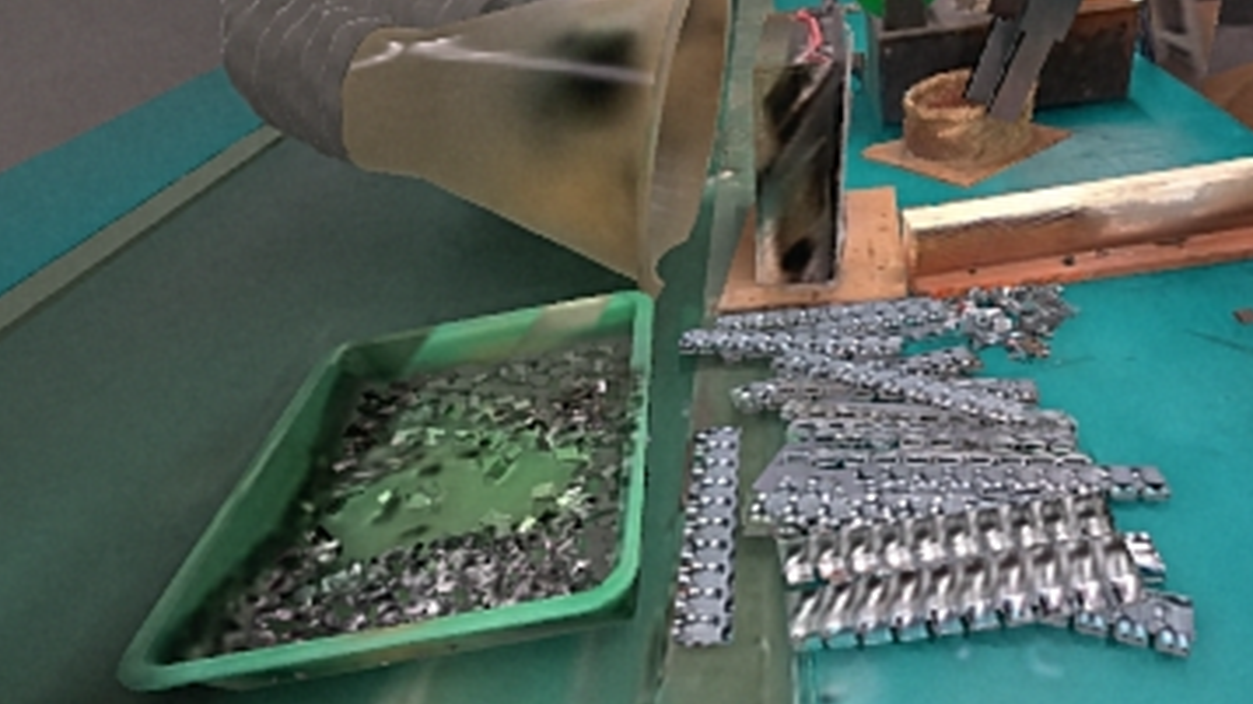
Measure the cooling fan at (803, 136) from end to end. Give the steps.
Actual size ≈ 14.6 cm
Edges: (803, 7), (803, 283)
Apparent size = 283 - 7 = 276 px
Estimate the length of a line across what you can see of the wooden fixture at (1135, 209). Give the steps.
Actual size ≈ 5.0 cm
Edges: (1131, 175), (1144, 272)
Apparent size = √((1144 - 1131)² + (272 - 175)²) = 98 px
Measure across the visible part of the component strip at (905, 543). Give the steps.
Actual size ≈ 11.1 cm
Edges: (780, 562), (1112, 512)
Apparent size = √((1112 - 780)² + (562 - 512)²) = 336 px
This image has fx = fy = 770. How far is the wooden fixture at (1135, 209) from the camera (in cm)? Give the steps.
Depth = focal length × actual size / apparent size = 770 × 5.0 / 98 = 39.3 cm
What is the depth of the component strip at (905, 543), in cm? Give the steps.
Depth = focal length × actual size / apparent size = 770 × 11.1 / 336 = 25.4 cm
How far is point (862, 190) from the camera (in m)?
0.498
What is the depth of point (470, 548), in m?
0.307
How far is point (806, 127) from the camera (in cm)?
35.9
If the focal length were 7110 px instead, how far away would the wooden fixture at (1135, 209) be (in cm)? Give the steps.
Depth = focal length × actual size / apparent size = 7110 × 5.0 / 98 = 362.8 cm
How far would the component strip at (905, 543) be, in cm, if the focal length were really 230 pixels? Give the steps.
Depth = focal length × actual size / apparent size = 230 × 11.1 / 336 = 7.6 cm
